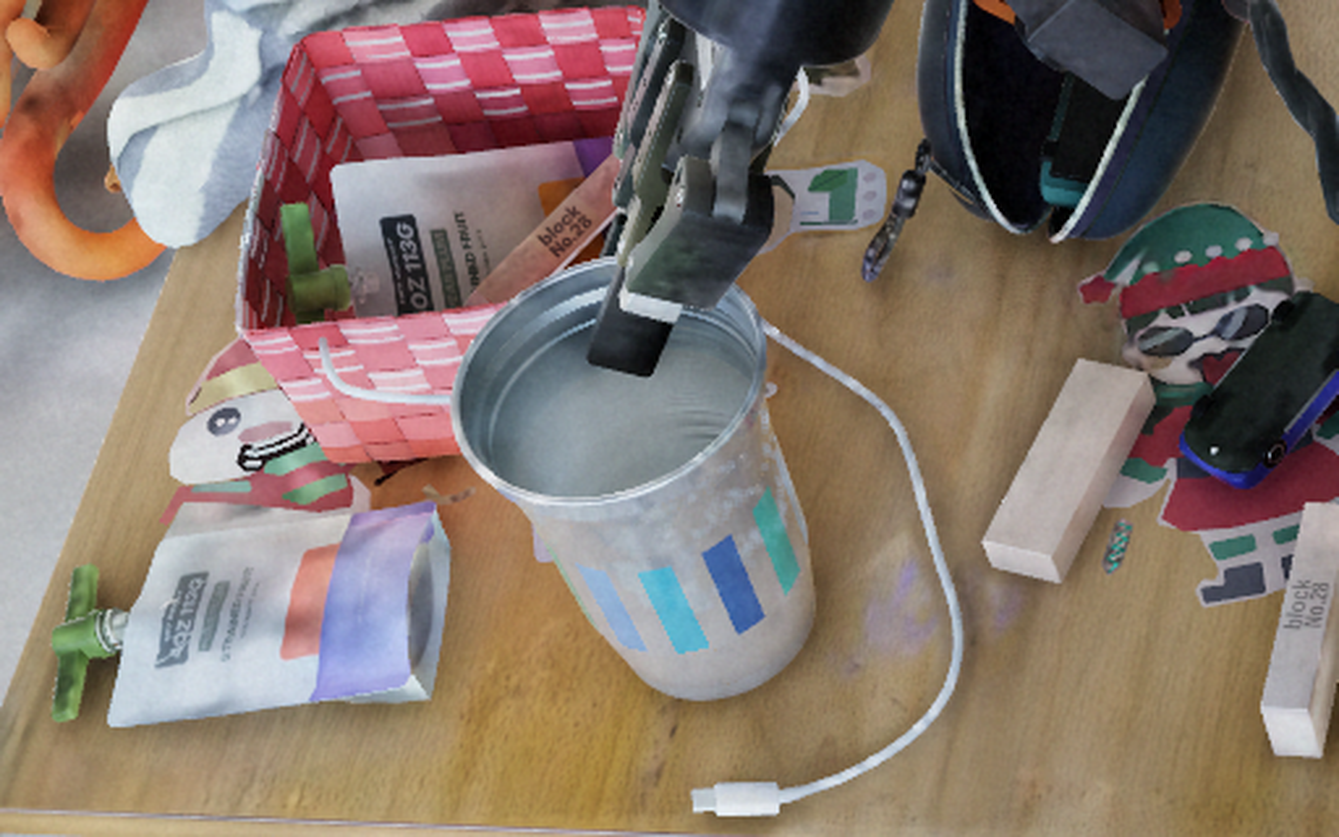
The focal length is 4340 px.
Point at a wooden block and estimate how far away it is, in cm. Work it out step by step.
Pixel: (1073, 440)
Opposite edges: (1030, 449), (1108, 489)
Apparent size = √((1108 - 1030)² + (489 - 449)²) = 88 px
Real size ≈ 2.7 cm
Distance = focal length · real size / apparent size = 4340 · 2.7 / 88 = 133.2 cm
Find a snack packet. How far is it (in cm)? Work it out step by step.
Pixel: (210, 621)
Opposite edges: (96, 637), (447, 598)
Apparent size = √((447 - 96)² + (637 - 598)²) = 353 px
Real size ≈ 11.8 cm
Distance = focal length · real size / apparent size = 4340 · 11.8 / 353 = 145.1 cm
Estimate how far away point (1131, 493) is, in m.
1.361
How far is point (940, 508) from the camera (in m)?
1.380
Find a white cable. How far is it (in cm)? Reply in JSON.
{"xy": [725, 799], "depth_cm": 131.5}
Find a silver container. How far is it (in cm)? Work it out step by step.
Pixel: (686, 498)
Opposite edges: (583, 261), (676, 698)
Apparent size = √((676 - 583)² + (698 - 261)²) = 447 px
Real size ≈ 14.1 cm
Distance = focal length · real size / apparent size = 4340 · 14.1 / 447 = 136.9 cm
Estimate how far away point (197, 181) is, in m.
1.556
